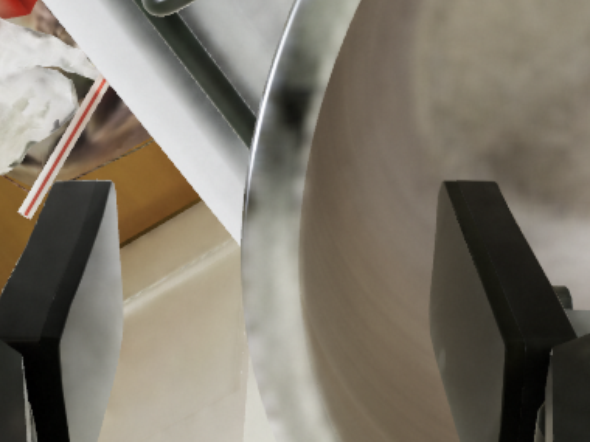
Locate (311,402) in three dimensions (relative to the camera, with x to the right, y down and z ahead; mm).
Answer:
(2, 25, 140)

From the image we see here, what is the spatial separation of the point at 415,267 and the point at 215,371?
2.601ft

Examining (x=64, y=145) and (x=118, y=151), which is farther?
(x=118, y=151)

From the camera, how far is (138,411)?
1.021m

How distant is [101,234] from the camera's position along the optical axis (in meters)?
0.110

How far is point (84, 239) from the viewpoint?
106 millimetres

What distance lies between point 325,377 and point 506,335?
0.241ft

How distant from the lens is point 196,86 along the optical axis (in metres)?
0.262

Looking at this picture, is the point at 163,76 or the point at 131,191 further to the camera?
the point at 131,191

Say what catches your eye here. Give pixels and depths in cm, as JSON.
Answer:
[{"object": "straw", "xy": [33, 196], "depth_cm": 51.7}]

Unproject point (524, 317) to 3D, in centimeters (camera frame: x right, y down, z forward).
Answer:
(2.1, 0.9, 9.5)

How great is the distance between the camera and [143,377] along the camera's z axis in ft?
3.508

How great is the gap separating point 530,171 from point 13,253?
48.00 inches

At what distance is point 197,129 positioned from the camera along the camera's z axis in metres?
0.264

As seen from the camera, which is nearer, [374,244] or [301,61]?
[301,61]

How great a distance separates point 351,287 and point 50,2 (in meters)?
0.109

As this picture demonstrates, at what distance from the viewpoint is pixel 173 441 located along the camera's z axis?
0.926 metres

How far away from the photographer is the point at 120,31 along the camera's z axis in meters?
0.250
